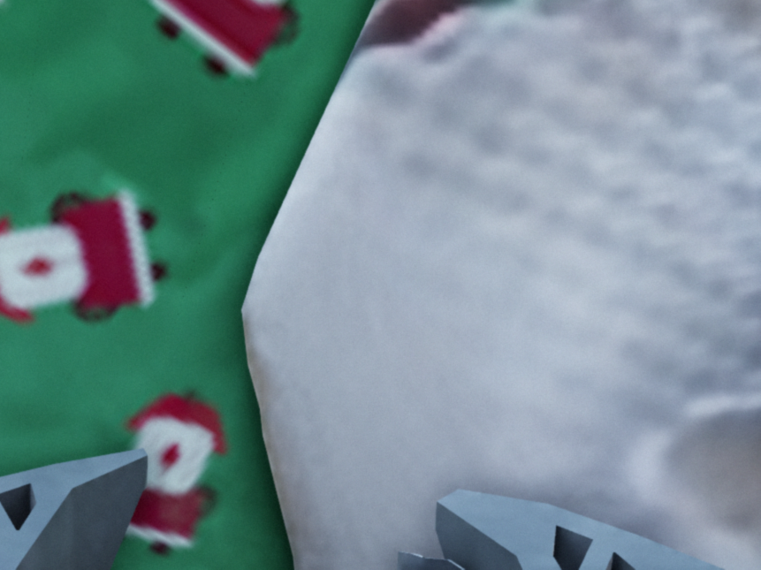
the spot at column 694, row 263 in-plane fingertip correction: Right: 4.9 cm; up: 2.9 cm.
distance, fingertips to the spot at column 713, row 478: 5.7 cm.
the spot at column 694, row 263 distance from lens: 12.5 cm.
